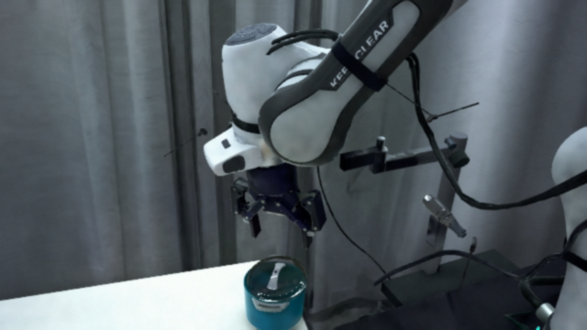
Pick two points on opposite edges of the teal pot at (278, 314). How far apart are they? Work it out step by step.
Real size ≈ 11.1 cm
Edge pixels: (244, 296), (301, 315)
Size in pixels = √((301 - 244)² + (315 - 296)²) = 60 px
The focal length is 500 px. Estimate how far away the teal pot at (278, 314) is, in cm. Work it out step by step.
Depth = focal length × real size / size in pixels = 500 × 11.1 / 60 = 92.5 cm
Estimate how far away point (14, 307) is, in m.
0.92
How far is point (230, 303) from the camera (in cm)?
95.5
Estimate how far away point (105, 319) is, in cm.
90.6
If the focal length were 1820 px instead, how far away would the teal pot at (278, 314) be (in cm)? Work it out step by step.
Depth = focal length × real size / size in pixels = 1820 × 11.1 / 60 = 336.7 cm
